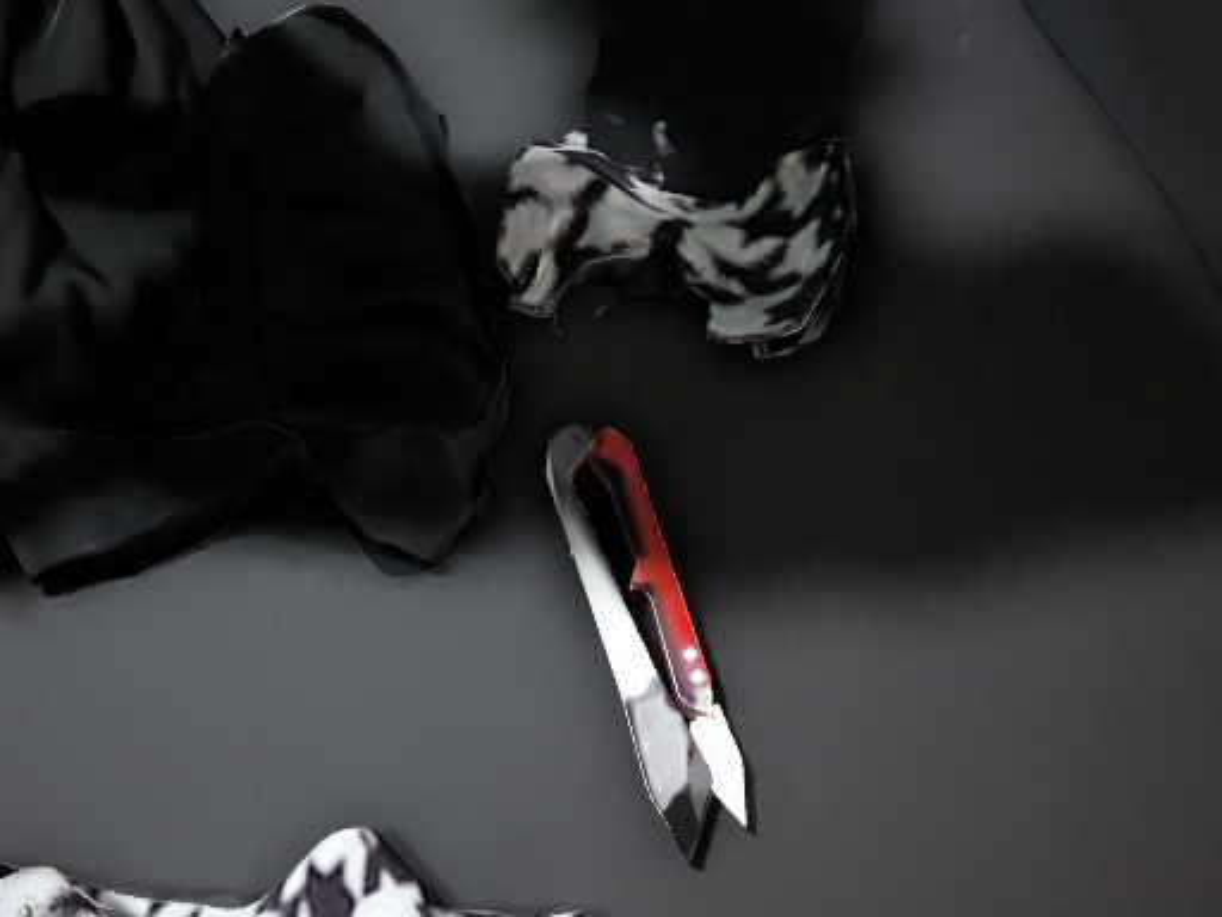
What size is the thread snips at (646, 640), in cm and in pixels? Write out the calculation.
True span ≈ 9.5 cm
Opposite edges: (570, 422), (706, 809)
Span in pixels = √((706 − 570)² + (809 − 422)²) = 410 px
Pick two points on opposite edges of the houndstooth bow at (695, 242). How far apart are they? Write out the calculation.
True span ≈ 8.5 cm
Opposite edges: (499, 231), (856, 251)
Span in pixels = √((856 − 499)² + (251 − 231)²) = 358 px
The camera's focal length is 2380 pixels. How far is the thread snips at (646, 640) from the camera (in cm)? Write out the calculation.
Distance from the camera = focal length × true span ÷ span in pixels = 2380 × 9.5 ÷ 410 = 55.1 cm
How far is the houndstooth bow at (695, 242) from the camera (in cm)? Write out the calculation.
Distance from the camera = focal length × true span ÷ span in pixels = 2380 × 8.5 ÷ 358 = 56.5 cm
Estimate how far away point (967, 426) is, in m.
0.55
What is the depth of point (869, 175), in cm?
58.1
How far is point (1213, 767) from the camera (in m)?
0.52
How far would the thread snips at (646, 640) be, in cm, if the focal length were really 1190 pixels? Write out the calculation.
Distance from the camera = focal length × true span ÷ span in pixels = 1190 × 9.5 ÷ 410 = 27.6 cm
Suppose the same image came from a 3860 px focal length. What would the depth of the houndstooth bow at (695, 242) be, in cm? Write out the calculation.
Distance from the camera = focal length × true span ÷ span in pixels = 3860 × 8.5 ÷ 358 = 91.6 cm
